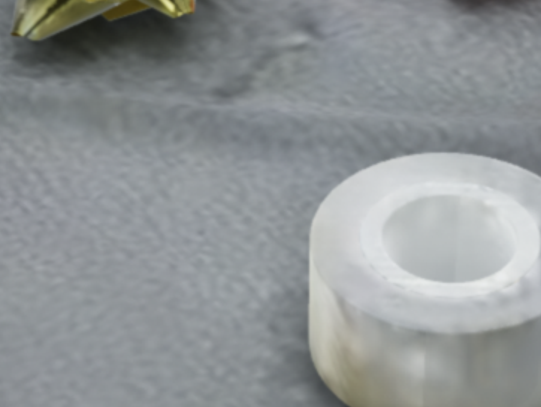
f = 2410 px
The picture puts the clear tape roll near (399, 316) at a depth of 443 mm.
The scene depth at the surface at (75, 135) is 530 mm.
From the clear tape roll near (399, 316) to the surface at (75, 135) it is 115 mm.
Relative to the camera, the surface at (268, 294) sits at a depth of 490 mm.
